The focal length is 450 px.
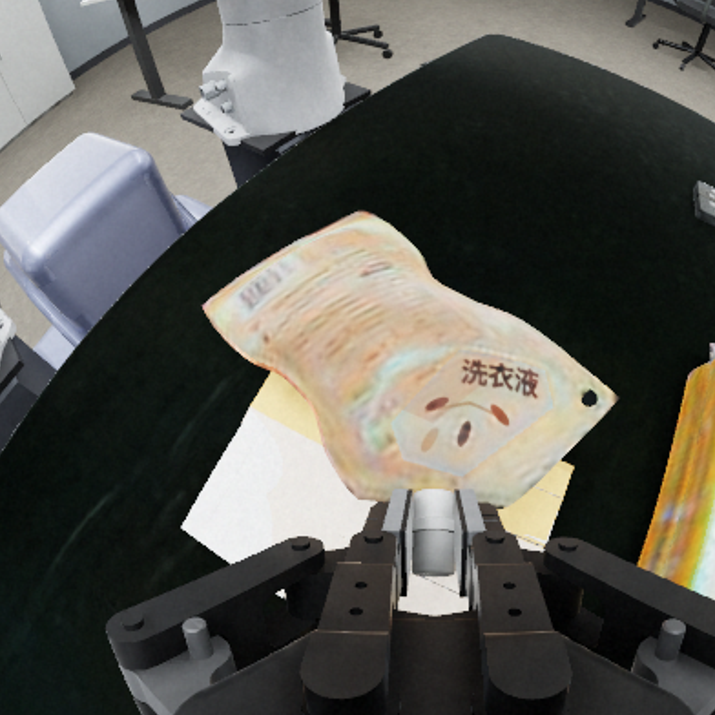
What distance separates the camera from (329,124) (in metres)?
0.482

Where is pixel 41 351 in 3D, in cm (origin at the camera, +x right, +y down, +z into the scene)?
(-70.4, -2.8, 83.6)

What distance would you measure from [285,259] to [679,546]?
26.8cm

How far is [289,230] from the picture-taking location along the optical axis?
39.5 cm

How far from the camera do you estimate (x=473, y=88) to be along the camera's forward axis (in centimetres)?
50.9

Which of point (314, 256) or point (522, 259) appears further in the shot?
point (522, 259)

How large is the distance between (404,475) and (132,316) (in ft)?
1.023

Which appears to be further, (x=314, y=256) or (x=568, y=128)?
(x=568, y=128)

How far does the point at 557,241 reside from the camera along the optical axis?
0.360 m

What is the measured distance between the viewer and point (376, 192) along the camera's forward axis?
1.344ft

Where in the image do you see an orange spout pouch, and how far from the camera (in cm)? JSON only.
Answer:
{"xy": [449, 422], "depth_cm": 16.0}

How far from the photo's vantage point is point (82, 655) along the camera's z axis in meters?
0.233

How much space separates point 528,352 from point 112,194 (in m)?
0.497

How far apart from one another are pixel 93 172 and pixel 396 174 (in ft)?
1.192

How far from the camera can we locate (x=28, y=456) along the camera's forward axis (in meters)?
0.314

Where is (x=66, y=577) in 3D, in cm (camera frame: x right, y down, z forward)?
(-22.4, 15.4, 26.2)

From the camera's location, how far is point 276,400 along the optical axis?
0.308 metres
